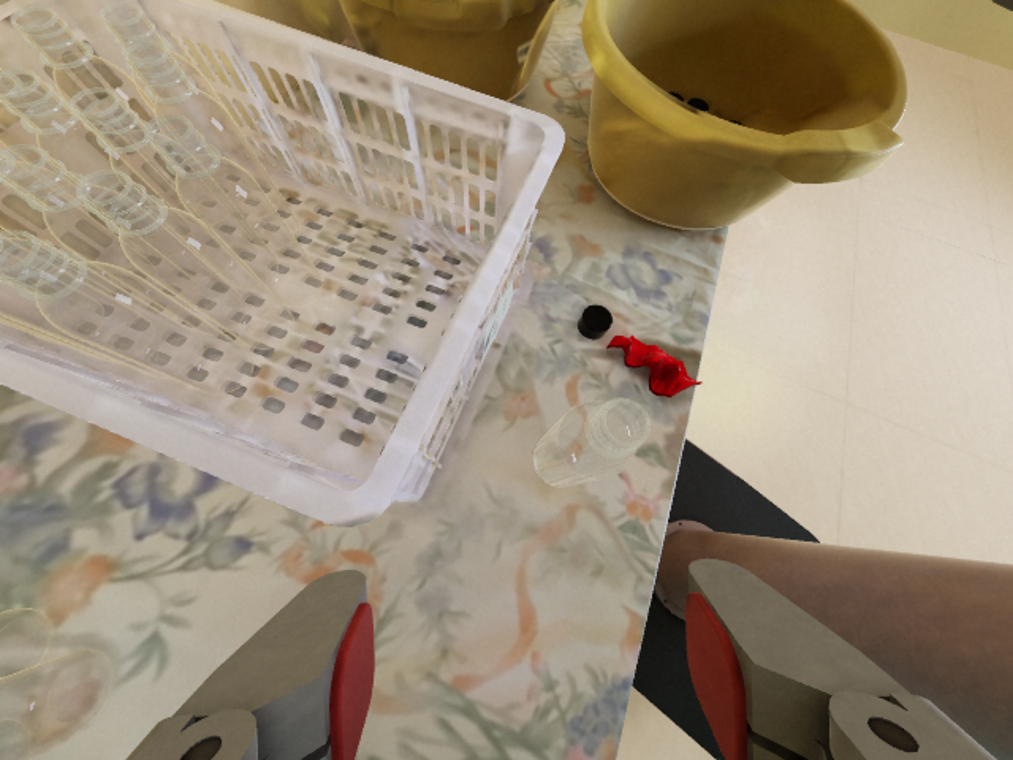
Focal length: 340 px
- true width of the bottle seen at [233, 306]: 2.1 inches
- range to the clear bottle seen at [564, 461]: 9.1 inches
- the white plastic crate seen at [236, 455] z-depth: 6.5 inches
